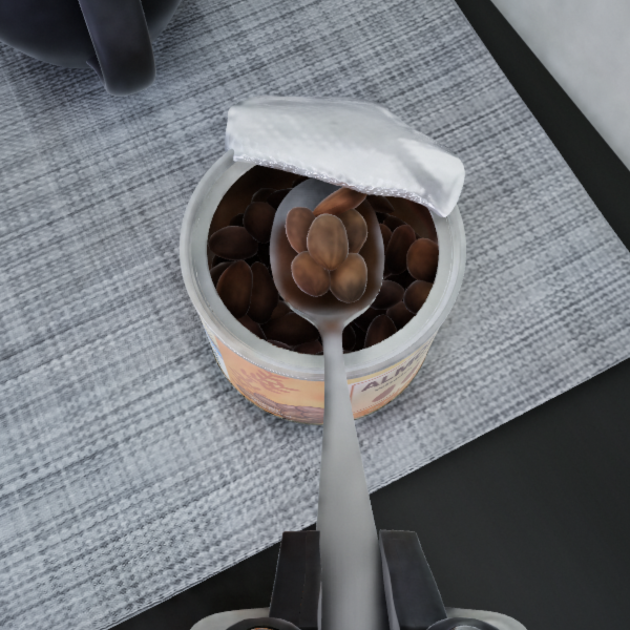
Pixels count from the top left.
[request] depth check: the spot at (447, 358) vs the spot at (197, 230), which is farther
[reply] the spot at (447, 358)
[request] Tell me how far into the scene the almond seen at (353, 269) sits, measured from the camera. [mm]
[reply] approximately 221 mm
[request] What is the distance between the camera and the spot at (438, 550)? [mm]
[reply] approximately 257 mm
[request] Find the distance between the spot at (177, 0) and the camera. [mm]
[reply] approximately 301 mm
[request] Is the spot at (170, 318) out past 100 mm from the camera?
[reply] yep
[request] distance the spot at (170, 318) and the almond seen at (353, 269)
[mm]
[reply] approximately 92 mm
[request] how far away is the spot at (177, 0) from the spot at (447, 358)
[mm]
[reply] approximately 175 mm
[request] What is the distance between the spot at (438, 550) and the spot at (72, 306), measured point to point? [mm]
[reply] approximately 159 mm
